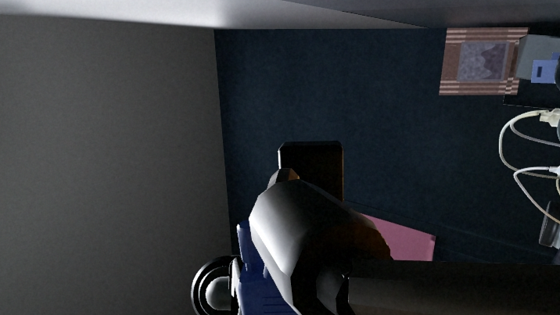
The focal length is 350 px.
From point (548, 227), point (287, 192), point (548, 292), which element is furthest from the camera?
point (548, 227)

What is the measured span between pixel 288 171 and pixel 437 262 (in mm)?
60

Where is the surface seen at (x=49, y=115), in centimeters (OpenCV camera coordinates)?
(-93.9, -16.8, 161.6)

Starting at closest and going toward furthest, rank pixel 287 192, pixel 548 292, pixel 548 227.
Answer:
pixel 548 292 < pixel 287 192 < pixel 548 227

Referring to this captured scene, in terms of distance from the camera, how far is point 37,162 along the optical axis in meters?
1.609

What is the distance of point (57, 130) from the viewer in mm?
1646

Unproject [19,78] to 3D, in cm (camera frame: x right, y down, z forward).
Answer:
(-98.6, -29.7, 152.3)

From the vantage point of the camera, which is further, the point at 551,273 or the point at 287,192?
the point at 287,192

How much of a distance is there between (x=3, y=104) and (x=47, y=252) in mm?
652

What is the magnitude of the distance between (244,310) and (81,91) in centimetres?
182.4

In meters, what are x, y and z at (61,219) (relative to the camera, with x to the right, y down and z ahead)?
(-0.966, 0.286, 1.712)

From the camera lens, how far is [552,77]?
0.622 m

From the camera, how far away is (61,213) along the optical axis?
5.605 ft

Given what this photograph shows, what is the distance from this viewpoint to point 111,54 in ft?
5.773

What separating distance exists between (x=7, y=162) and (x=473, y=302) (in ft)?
6.060

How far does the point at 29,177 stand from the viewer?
1.597m

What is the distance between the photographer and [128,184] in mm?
1923

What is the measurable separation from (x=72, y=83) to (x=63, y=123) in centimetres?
17.5

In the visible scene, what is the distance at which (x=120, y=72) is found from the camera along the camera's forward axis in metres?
1.804

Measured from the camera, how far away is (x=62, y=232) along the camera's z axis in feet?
5.653

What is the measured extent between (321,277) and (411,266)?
0.039 ft
